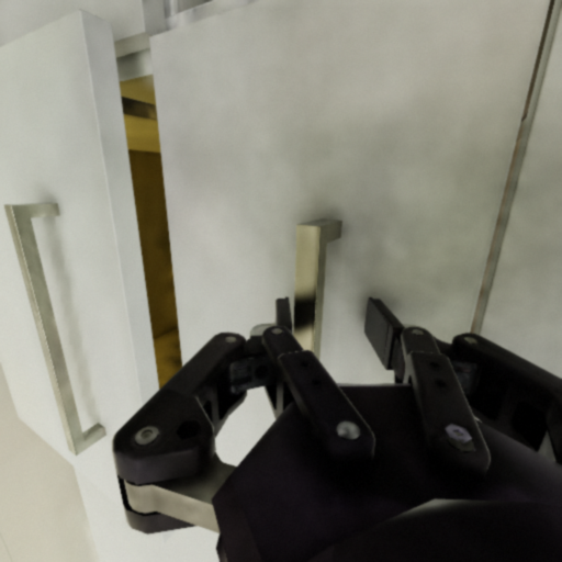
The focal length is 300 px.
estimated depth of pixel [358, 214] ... 0.161m.
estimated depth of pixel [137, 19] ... 0.200m.
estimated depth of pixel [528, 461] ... 0.070m.
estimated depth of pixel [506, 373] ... 0.101m.
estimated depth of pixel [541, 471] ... 0.067m.
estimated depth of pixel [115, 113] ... 0.196m.
